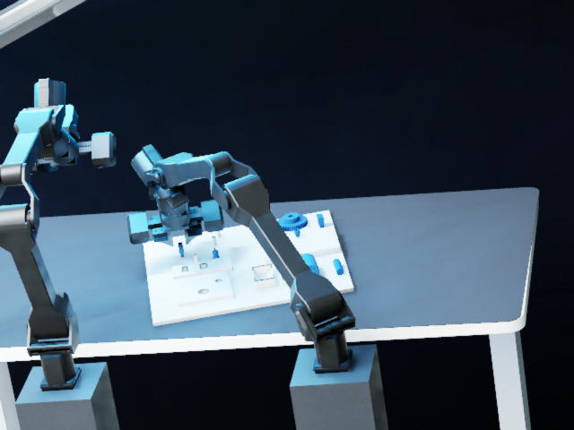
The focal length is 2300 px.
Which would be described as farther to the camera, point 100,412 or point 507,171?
point 507,171

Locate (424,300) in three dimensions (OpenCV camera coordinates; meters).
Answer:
(0.254, 0.158, 4.253)

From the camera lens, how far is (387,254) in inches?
175.62

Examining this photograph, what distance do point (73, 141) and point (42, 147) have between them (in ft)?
0.568

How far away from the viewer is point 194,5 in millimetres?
4984

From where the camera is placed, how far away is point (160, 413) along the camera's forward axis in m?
5.437

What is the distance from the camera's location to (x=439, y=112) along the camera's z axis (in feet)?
16.429

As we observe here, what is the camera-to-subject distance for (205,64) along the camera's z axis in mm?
5037

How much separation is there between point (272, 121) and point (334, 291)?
109.5cm

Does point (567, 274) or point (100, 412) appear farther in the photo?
point (567, 274)

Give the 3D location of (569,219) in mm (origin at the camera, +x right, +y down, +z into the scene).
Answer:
(622, 9, 5072)

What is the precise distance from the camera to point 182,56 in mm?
5036

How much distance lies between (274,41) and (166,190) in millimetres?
722

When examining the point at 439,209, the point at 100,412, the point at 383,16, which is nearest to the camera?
the point at 100,412

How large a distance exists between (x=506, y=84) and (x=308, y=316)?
1147 mm

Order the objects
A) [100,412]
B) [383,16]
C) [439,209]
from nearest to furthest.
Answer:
[100,412] → [439,209] → [383,16]

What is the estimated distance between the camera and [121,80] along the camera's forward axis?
5076 mm

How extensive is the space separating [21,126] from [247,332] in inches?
22.28

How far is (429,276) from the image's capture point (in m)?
4.345

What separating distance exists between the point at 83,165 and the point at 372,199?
2.616 feet

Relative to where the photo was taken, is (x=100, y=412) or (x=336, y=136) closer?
(x=100, y=412)

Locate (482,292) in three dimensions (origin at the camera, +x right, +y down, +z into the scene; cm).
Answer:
(36.0, 14.3, 425.0)

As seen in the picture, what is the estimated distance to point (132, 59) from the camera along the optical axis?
5052 millimetres
